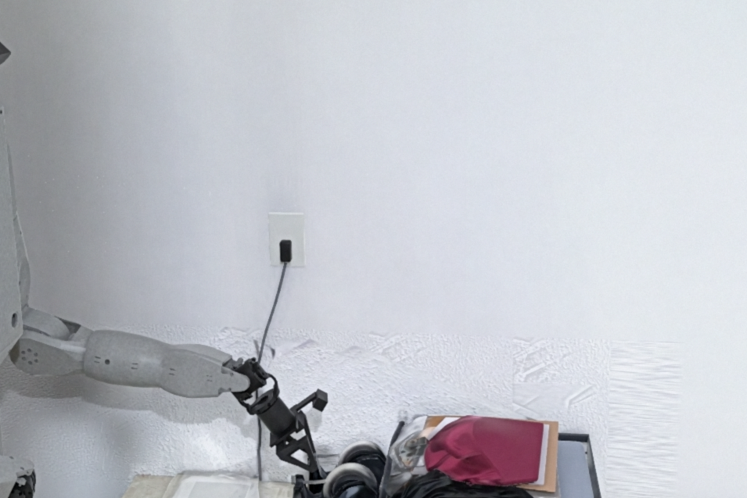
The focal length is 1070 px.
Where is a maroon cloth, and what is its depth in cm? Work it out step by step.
Location: (463, 439)
Edges: (427, 444), (540, 456)
Size in the image = sqrt((540 - 427)**2 + (456 - 444)**2) = 114 px
True size ~ 21.3 cm
Distance from the camera = focal length * true size / size in the image = 1070 * 21.3 / 114 = 199.9 cm
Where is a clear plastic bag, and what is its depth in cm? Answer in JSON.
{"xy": [215, 494], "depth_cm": 228.0}
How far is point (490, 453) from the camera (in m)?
1.997
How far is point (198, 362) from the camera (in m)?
2.059
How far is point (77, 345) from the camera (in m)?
2.103
